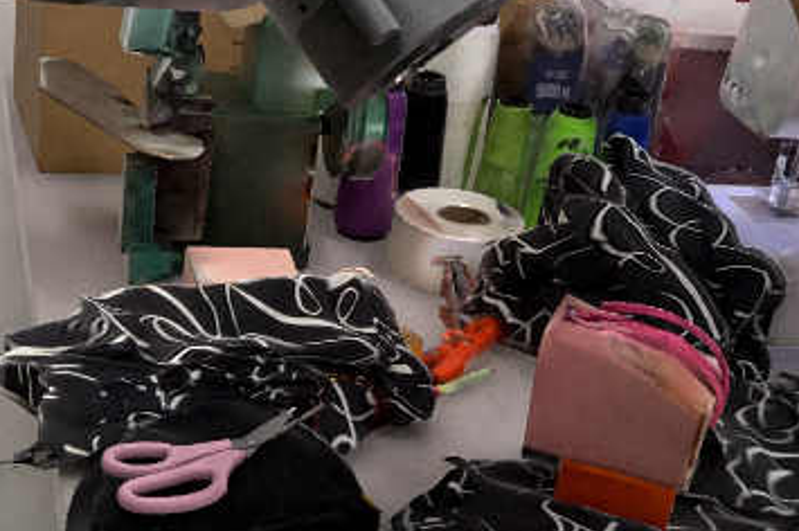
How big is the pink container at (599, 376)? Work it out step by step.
Physical size: about 10.7 cm
Edges: (536, 362), (720, 413)
Apparent size = sqrt((720 - 536)^2 + (413 - 362)^2) = 191 px
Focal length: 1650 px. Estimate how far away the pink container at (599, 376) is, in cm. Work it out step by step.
Distance = focal length * physical size / apparent size = 1650 * 10.7 / 191 = 92.4 cm
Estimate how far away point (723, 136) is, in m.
1.45
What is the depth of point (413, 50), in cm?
66.4
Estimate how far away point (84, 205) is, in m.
1.35
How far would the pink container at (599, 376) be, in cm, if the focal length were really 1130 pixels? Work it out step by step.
Distance = focal length * physical size / apparent size = 1130 * 10.7 / 191 = 63.3 cm
